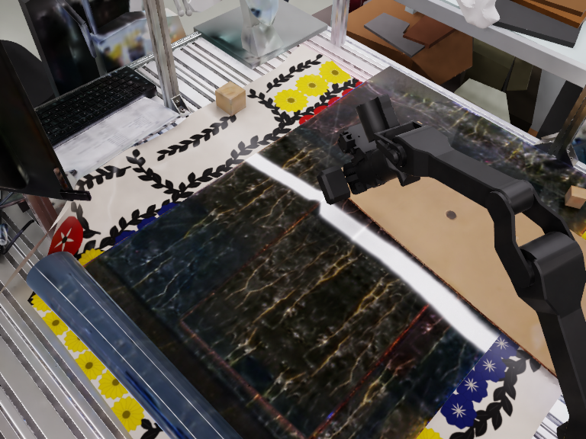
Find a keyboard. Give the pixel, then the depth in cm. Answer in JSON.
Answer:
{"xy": [59, 115], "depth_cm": 116.9}

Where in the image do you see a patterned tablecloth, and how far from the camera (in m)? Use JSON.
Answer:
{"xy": [127, 203], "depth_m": 1.029}

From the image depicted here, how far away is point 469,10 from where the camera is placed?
4.500ft

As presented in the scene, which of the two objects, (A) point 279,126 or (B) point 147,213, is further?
(A) point 279,126

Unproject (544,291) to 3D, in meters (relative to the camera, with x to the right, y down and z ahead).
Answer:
(0.289, 0.083, 0.603)

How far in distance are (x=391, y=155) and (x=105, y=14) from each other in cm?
98.8

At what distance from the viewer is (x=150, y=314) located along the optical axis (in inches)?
34.87

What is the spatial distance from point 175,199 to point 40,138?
0.366m

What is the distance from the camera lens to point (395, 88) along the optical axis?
4.283 ft

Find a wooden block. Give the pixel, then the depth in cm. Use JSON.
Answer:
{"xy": [571, 196], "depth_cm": 105.6}

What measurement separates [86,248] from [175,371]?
32.8 cm

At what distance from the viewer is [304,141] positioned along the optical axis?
3.840ft

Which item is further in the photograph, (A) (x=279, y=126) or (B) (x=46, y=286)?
(A) (x=279, y=126)

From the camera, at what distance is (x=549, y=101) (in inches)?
88.35

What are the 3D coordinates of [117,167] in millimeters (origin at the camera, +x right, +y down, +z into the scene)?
(-360, -107, 1072)

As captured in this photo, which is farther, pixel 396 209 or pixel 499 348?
pixel 396 209

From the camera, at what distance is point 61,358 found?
84.4 centimetres

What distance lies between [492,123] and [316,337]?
708mm

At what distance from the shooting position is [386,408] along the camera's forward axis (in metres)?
0.801

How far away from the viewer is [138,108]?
1203 mm
